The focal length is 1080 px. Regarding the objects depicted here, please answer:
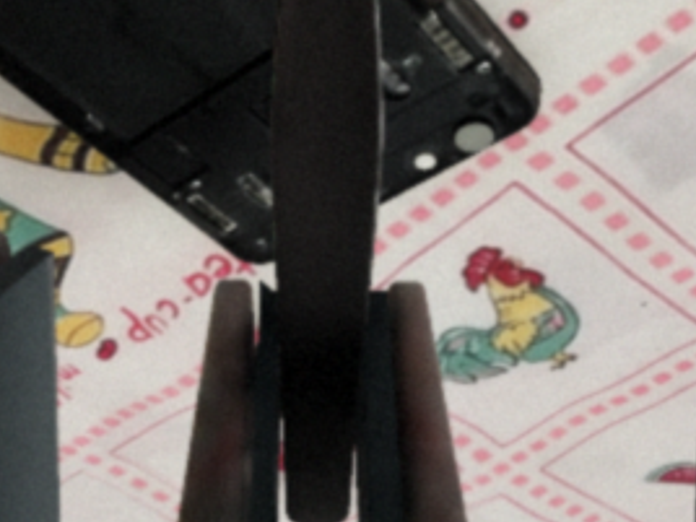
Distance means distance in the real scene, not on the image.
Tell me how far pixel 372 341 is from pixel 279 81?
38 mm

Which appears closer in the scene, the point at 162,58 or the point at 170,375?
the point at 162,58

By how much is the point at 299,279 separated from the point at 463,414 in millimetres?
186

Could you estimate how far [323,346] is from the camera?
0.368ft

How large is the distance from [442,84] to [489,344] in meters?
0.087

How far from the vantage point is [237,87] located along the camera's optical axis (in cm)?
18.9

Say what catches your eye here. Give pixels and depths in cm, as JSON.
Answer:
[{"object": "black tweezers", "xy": [331, 172], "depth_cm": 8.9}]

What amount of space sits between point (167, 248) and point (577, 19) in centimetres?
9.8

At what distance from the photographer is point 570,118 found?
20.9 cm

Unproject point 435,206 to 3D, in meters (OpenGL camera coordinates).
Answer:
(0.018, 0.011, -0.225)

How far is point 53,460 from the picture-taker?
63mm

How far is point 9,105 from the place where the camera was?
0.658 ft

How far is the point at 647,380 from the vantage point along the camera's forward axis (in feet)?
0.895

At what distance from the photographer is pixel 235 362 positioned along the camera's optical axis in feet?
0.353

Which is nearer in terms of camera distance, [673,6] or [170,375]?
[673,6]

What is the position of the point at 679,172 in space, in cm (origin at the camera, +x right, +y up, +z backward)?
(6.7, 1.8, -21.9)

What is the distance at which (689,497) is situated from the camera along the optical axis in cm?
31.8
